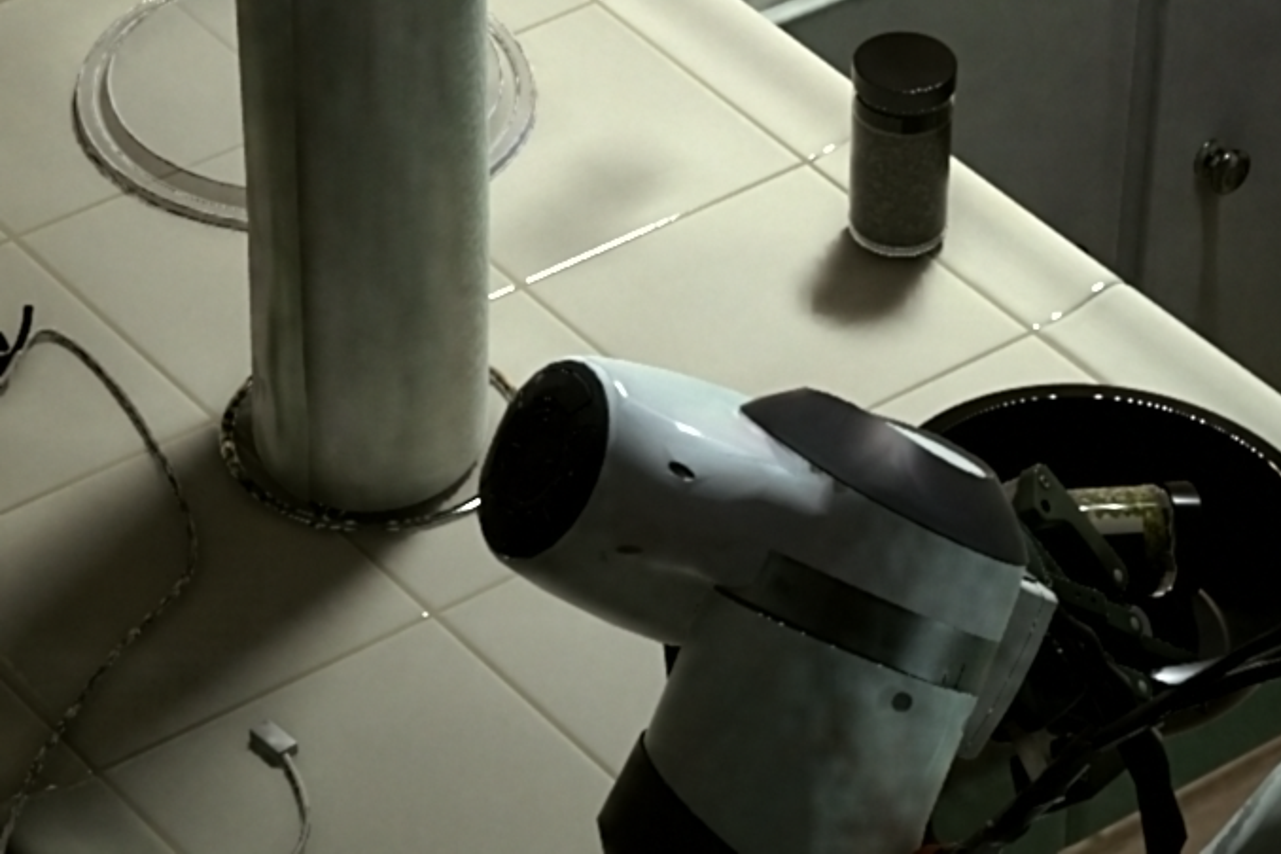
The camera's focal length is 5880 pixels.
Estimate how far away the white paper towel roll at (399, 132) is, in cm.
228.0
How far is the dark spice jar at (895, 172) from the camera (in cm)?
247.0
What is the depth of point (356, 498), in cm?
234.0
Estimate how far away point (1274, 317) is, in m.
3.54
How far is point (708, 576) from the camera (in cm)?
189.0
